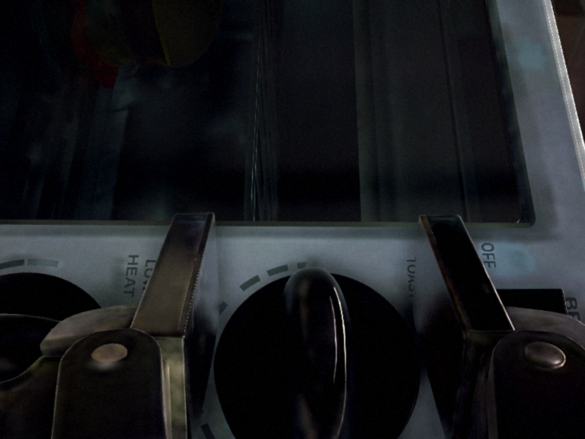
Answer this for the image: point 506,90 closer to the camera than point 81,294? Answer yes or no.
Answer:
No
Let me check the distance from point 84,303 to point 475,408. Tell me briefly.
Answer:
7.5 cm
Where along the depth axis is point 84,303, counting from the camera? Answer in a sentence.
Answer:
Its depth is about 12.9 cm.
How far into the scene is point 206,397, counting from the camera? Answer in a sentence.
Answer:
The camera is 12.1 cm from point 206,397.
